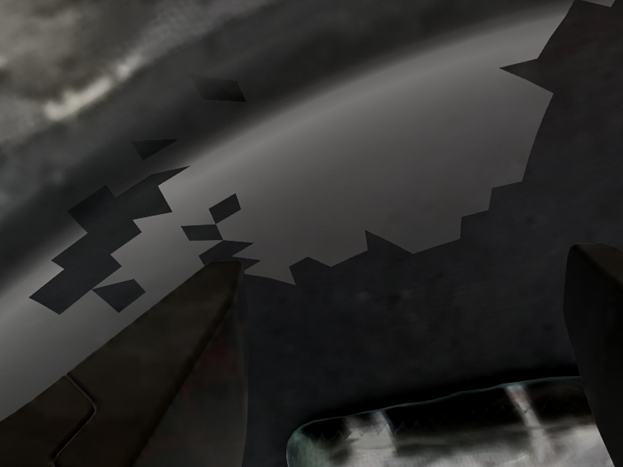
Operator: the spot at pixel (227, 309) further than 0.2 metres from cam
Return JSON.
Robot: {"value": false}
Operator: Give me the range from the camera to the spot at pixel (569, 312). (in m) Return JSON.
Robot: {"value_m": 0.108}
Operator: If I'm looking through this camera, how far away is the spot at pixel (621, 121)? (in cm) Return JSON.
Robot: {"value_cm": 19.8}
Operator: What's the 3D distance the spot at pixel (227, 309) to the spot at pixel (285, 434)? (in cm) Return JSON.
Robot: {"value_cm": 16.0}
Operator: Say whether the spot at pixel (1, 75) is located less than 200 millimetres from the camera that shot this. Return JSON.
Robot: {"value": true}
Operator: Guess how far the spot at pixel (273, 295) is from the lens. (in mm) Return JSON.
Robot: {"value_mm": 210}
